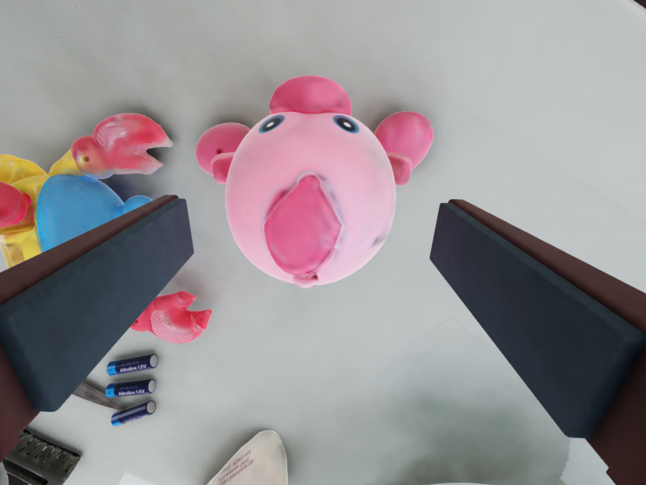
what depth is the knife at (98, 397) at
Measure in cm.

30.3 cm

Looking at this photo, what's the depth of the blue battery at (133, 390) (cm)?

28.9 cm

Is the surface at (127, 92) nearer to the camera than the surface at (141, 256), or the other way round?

The surface at (141, 256)

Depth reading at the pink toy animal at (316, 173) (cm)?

8.2 cm

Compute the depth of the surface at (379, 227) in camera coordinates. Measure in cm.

9.4 cm

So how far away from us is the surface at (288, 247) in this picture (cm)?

8.4 cm

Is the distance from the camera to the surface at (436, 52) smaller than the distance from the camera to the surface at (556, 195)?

Yep

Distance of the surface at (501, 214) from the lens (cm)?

24.0 cm

